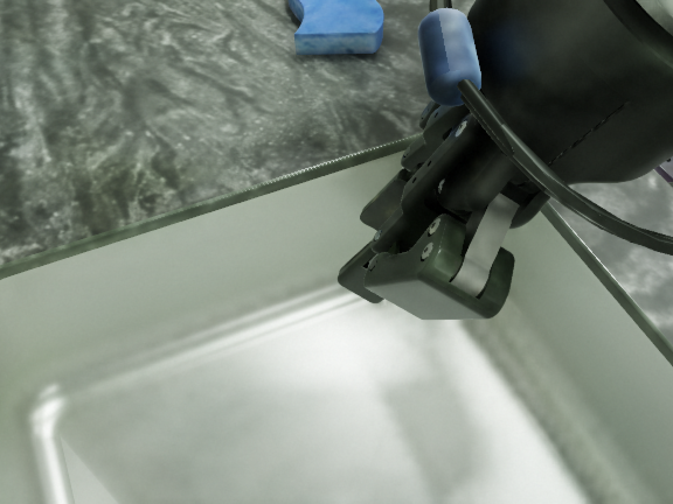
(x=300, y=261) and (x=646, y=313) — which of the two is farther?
(x=300, y=261)

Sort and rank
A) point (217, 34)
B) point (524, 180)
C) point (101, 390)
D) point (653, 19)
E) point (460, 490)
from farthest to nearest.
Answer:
point (217, 34) → point (101, 390) → point (460, 490) → point (524, 180) → point (653, 19)

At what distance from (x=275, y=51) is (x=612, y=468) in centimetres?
41.2

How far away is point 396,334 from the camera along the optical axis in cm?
61.7

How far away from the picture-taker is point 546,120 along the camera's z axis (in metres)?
0.203

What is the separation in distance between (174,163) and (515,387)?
30.8 cm

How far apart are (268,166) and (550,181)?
36.8cm

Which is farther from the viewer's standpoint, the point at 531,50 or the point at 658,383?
the point at 658,383

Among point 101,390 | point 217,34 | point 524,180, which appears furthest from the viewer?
point 217,34

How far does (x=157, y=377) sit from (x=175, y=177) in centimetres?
16.4

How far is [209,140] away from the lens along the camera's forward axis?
55.7 centimetres

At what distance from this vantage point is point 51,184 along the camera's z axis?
0.529 metres

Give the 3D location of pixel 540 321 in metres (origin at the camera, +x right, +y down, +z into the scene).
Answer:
(0.153, 0.052, 0.570)

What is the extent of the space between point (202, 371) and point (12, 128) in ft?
0.774

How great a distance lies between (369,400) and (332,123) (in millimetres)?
214

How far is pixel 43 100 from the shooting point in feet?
1.933

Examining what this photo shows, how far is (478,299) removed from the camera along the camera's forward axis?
0.223m

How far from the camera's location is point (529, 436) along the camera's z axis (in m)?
0.557

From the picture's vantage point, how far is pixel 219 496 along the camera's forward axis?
1.751ft

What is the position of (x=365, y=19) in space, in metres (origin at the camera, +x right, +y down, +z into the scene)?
(0.023, -0.191, 0.619)

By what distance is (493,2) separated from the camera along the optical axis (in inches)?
8.30

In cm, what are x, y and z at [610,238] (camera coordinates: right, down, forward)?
(17.8, -0.9, 49.2)
